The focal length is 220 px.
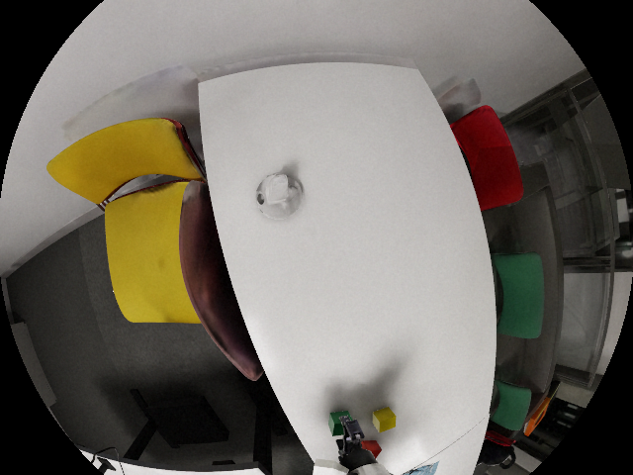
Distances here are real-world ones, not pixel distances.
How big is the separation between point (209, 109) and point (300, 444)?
193.0 centimetres

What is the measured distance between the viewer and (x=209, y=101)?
44.5 centimetres

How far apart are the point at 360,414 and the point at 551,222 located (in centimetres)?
161.1

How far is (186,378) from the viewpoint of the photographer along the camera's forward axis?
39.42 inches

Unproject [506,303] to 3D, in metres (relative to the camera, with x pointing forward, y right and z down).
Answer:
(0.823, 1.016, 0.351)

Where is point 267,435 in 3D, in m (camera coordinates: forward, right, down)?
(0.773, -0.248, 1.006)

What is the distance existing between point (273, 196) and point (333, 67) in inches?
18.48

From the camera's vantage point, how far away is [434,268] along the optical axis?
1.700ft

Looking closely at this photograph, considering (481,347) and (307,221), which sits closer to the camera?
(307,221)

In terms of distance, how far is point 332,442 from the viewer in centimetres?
43.1

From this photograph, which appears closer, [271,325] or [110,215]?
[271,325]

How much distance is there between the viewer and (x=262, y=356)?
0.43 m

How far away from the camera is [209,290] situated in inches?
16.76

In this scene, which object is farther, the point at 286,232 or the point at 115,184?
the point at 115,184

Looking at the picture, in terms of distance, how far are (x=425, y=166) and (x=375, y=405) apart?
26.52 inches

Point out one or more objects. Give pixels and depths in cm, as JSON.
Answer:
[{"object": "green chair", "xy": [521, 297], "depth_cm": 73.0}, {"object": "white holder", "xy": [284, 192], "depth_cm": 37.6}, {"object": "yellow chair", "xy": [109, 158], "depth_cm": 38.0}, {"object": "red chair", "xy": [494, 144], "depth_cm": 69.1}, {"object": "yellow block", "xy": [386, 424], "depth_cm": 41.2}]

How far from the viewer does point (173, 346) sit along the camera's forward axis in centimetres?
101.0

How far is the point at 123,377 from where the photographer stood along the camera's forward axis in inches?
35.05
